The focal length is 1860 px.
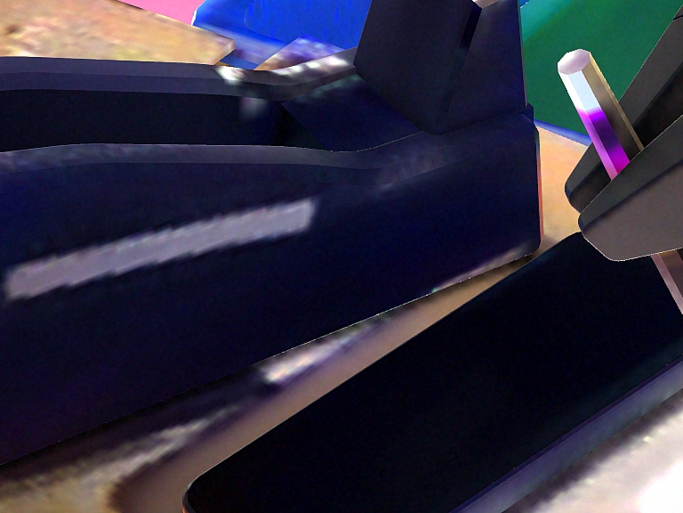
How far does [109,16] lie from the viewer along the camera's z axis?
0.725 metres

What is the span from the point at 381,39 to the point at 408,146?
4.3 cm

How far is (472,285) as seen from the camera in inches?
22.58

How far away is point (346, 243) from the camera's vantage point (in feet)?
1.762

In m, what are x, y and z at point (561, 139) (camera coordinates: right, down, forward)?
(0.075, -0.040, 0.634)

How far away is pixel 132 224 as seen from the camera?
0.494 m

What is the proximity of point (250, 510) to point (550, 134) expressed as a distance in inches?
8.23

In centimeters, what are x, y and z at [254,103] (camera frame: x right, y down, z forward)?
(-2.6, -4.6, 56.2)

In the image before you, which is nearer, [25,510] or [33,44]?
[25,510]

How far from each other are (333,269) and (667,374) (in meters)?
0.100

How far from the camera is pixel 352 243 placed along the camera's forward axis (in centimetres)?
53.8

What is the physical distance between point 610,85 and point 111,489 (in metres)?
0.536

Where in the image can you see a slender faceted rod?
[598,114]

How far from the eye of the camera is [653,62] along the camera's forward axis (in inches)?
12.46

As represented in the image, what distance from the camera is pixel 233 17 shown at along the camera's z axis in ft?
2.389

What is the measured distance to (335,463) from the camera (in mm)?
496

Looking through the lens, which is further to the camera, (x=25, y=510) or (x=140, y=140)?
(x=140, y=140)

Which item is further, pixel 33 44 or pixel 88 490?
pixel 33 44
